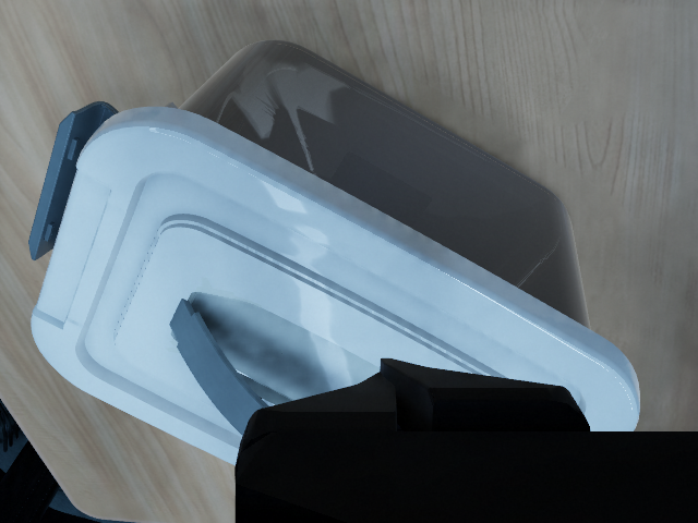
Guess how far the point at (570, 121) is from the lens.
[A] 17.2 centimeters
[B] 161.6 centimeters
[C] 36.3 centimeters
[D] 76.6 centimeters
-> [C] 36.3 centimeters
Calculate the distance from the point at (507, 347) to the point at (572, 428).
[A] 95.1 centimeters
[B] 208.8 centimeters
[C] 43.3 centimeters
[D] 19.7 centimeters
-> [D] 19.7 centimeters
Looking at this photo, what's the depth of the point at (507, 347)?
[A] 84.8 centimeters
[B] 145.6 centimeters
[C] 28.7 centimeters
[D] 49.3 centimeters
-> [C] 28.7 centimeters
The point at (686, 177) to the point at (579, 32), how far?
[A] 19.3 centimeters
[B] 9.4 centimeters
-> [B] 9.4 centimeters
